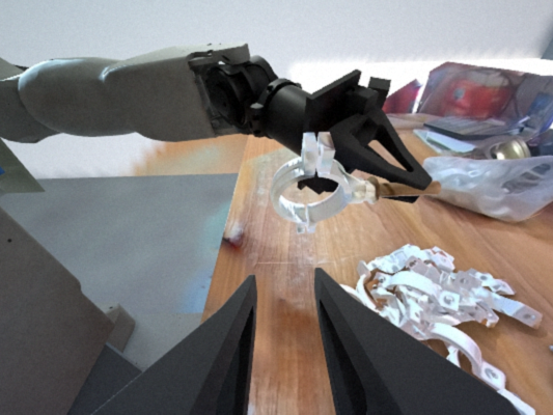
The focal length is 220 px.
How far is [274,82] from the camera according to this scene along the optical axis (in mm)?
216

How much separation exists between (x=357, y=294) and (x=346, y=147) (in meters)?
0.175

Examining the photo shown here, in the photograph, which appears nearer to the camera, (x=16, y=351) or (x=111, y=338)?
(x=16, y=351)

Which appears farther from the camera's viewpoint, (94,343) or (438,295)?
(94,343)

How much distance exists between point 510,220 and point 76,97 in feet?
2.161

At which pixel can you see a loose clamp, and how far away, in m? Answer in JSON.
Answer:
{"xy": [414, 314], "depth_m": 0.213}

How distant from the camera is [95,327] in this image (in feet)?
1.283

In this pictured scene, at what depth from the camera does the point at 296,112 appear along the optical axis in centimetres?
20.0

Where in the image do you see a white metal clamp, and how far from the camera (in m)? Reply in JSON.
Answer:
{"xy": [351, 189], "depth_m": 0.163}

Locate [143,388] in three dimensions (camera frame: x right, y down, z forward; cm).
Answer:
(-2.7, 3.7, 4.6)

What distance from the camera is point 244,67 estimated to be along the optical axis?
237 mm

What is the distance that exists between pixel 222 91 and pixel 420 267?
0.980ft

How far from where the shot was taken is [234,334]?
69 millimetres

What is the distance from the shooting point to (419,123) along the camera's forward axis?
2.191 ft

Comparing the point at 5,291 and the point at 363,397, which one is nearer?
the point at 363,397

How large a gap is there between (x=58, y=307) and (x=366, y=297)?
427 mm

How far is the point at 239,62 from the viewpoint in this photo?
0.233 meters

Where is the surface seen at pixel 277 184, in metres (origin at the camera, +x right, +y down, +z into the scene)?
(0.002, -0.017, 0.158)

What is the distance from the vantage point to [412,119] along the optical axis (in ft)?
2.297
